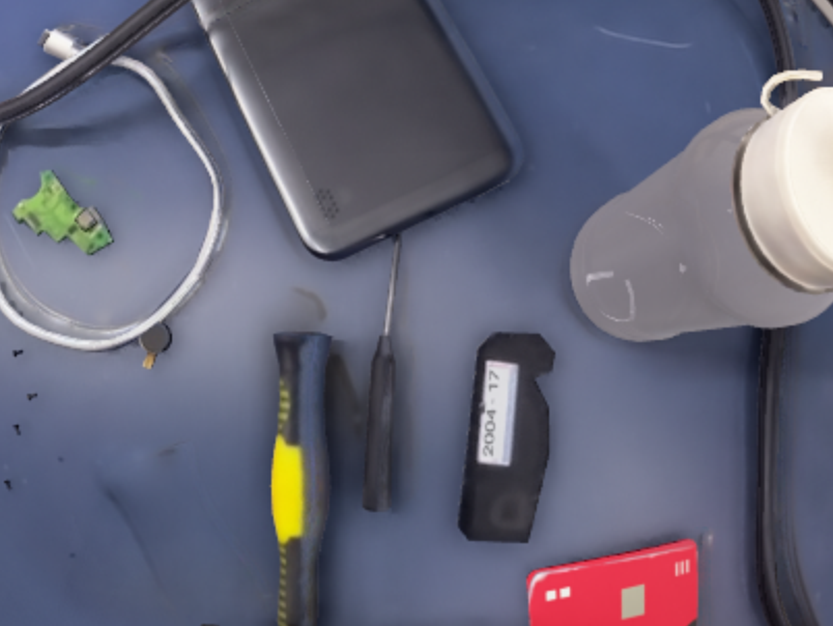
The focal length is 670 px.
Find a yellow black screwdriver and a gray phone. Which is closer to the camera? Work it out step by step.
Yellow black screwdriver: at (289, 479), depth ≈ 17.8 cm
Gray phone: at (347, 115), depth ≈ 20.4 cm
Comparison: 17.8 < 20.4
Closer to the camera: yellow black screwdriver
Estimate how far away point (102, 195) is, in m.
0.208
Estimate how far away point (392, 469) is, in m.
0.193
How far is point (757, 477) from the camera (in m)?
0.183
